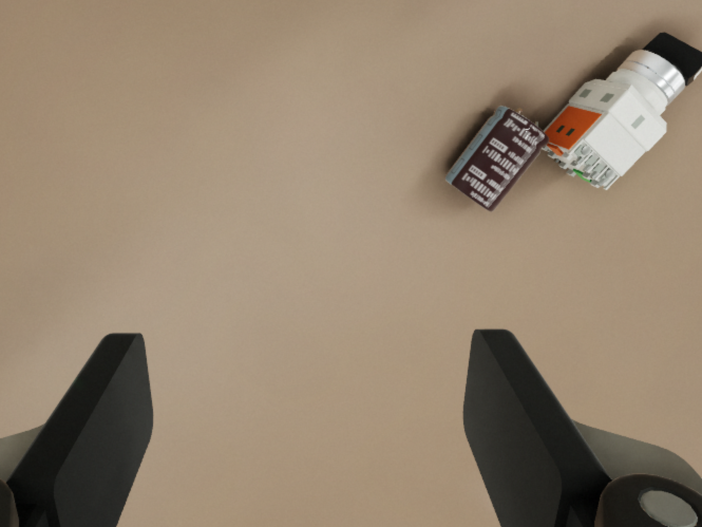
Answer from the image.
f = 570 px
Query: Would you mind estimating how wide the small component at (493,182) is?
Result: Approx. 0.029 metres
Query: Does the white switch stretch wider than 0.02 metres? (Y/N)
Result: Y
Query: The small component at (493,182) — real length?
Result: Approx. 0.044 metres
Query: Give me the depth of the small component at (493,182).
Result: Approx. 0.270 metres
